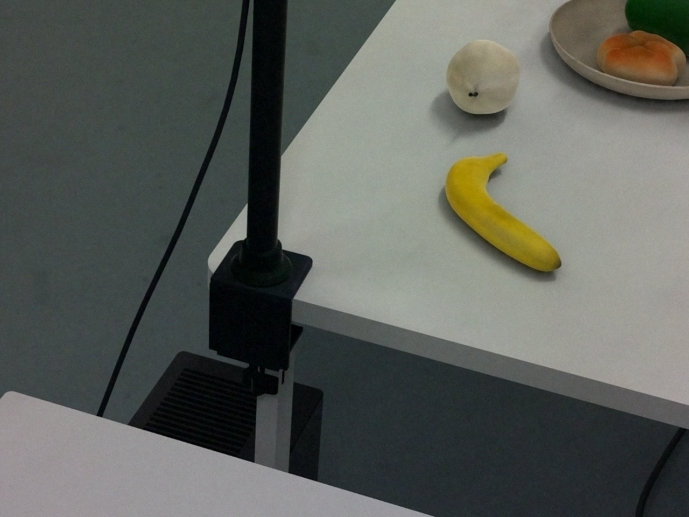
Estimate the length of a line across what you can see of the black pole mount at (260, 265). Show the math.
Real span ≈ 7.6 cm
Endpoints: (225, 256), (305, 277)
Span in the image = sqrt((305 - 225)^2 + (277 - 256)^2) = 83 px
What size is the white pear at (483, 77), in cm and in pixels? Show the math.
Real span ≈ 7.6 cm
Endpoints: (483, 39), (483, 113)
Span in the image = 113 - 39 = 74 px
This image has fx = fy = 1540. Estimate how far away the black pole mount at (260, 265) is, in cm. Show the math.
Distance from the camera = focal length * real span / span in the image = 1540 * 7.6 / 83 = 141.0 cm
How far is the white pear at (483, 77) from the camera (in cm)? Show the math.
Distance from the camera = focal length * real span / span in the image = 1540 * 7.6 / 74 = 158.2 cm
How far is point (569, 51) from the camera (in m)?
1.710
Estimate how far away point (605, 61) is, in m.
1.640
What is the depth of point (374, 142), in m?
1.544
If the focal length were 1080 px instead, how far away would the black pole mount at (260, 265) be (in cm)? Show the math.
Distance from the camera = focal length * real span / span in the image = 1080 * 7.6 / 83 = 98.9 cm
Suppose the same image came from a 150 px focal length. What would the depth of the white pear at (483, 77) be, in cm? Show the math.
Distance from the camera = focal length * real span / span in the image = 150 * 7.6 / 74 = 15.4 cm
